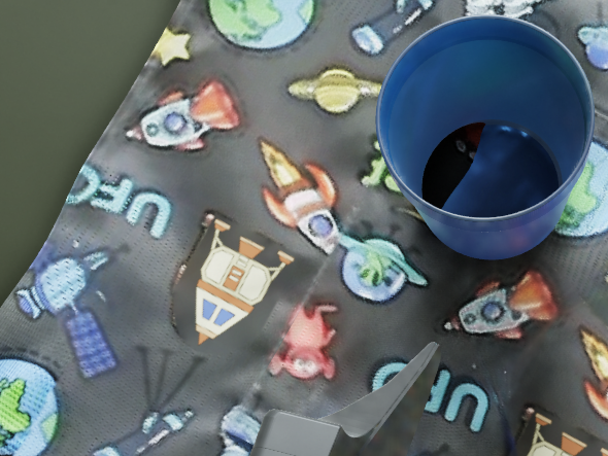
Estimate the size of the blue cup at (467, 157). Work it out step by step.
True size ≈ 8.2 cm
Opposite edges: (431, 231), (533, 23)
Apparent size = sqrt((533 - 431)^2 + (231 - 23)^2) = 232 px
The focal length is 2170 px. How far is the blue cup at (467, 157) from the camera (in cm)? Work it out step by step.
Depth = focal length * true size / apparent size = 2170 * 8.2 / 232 = 76.7 cm
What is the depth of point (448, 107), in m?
0.80
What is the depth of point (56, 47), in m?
0.84
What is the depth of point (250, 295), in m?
0.81
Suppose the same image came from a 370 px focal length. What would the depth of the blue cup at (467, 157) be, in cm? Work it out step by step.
Depth = focal length * true size / apparent size = 370 * 8.2 / 232 = 13.1 cm
